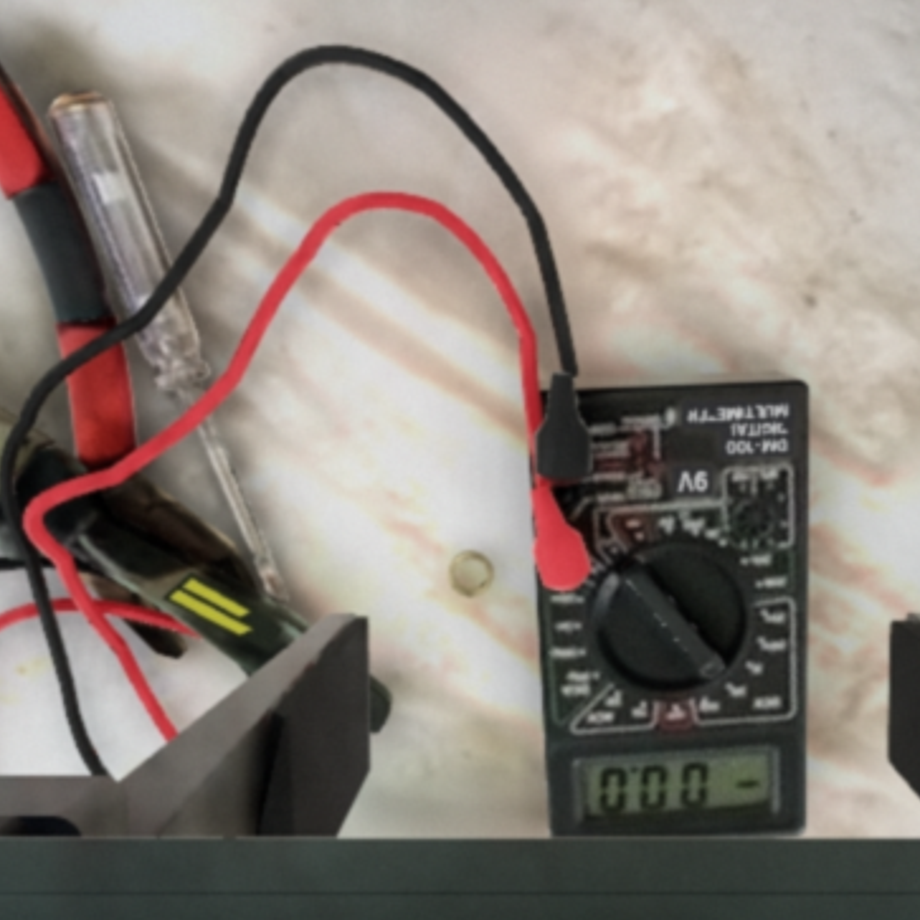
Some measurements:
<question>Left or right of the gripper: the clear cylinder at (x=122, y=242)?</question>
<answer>left</answer>
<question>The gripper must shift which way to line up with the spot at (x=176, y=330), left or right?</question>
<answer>left</answer>
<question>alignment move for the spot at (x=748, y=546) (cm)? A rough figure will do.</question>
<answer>right by 4; up by 1</answer>
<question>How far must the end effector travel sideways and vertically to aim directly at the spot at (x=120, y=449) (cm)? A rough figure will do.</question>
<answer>left by 12; up by 3</answer>
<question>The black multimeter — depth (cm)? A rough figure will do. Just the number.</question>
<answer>21</answer>
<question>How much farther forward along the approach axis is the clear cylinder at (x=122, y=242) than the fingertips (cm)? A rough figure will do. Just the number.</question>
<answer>8</answer>
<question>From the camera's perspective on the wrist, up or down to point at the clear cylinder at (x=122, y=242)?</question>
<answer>up</answer>
